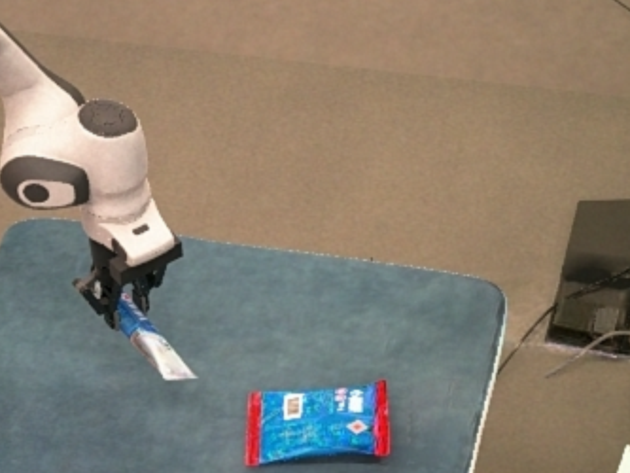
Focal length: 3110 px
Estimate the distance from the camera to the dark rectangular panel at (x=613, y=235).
It's about 5.21 m away.
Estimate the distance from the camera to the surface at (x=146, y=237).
3.79 m, roughly.
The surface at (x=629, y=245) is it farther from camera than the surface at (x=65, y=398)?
yes
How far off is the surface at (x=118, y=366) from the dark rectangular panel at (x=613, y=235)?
Looks like 1.40 m.
